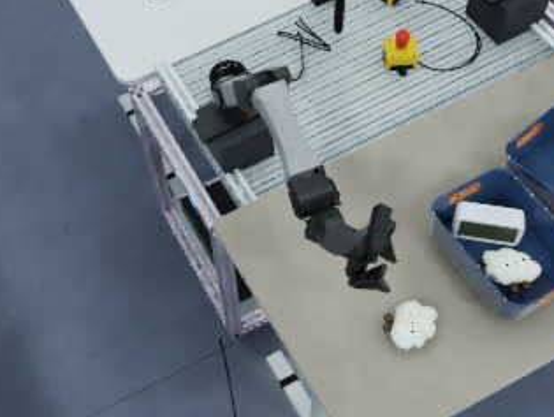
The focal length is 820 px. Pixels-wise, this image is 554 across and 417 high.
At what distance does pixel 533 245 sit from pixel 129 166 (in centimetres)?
165.0

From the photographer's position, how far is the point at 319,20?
231.6 cm

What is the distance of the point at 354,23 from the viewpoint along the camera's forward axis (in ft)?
7.563

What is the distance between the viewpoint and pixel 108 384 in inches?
101.49

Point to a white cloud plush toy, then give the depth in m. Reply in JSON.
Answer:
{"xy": [417, 328], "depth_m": 1.650}

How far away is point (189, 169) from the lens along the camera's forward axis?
2.096m

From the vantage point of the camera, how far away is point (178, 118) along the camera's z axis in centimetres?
312.5

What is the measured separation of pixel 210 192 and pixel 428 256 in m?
1.048

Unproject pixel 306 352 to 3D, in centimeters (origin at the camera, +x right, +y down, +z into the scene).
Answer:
(5.7, 28.8, 167.1)

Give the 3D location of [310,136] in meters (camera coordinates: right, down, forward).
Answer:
(0.082, -0.183, 2.106)

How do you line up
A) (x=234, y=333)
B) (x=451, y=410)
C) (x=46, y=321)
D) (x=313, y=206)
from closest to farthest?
1. (x=313, y=206)
2. (x=451, y=410)
3. (x=234, y=333)
4. (x=46, y=321)

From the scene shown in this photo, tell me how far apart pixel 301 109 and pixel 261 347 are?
85.9cm

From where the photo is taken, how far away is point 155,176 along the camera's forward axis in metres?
2.559

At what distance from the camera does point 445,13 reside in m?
2.316

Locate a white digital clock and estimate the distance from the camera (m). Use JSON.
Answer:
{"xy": [512, 229], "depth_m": 1.736}

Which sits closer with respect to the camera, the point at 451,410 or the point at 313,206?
the point at 313,206

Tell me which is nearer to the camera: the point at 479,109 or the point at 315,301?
the point at 315,301

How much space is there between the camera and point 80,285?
2760 mm

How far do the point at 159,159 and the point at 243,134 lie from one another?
23.90 inches
